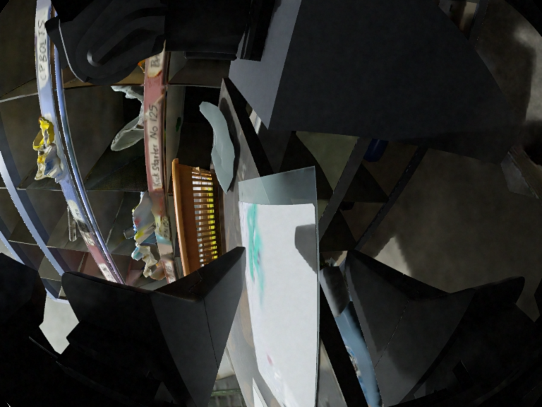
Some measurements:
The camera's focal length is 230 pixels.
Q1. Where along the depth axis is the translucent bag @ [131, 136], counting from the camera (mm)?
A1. about 364 mm

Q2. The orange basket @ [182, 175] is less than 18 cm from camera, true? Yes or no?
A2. no

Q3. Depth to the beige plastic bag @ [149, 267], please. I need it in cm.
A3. about 51.9 cm

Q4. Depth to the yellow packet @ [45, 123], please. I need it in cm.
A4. about 25.9 cm

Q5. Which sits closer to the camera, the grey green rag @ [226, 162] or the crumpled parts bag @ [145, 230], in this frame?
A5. the grey green rag

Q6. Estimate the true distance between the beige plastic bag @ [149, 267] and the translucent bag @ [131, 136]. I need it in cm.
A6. about 33.6 cm

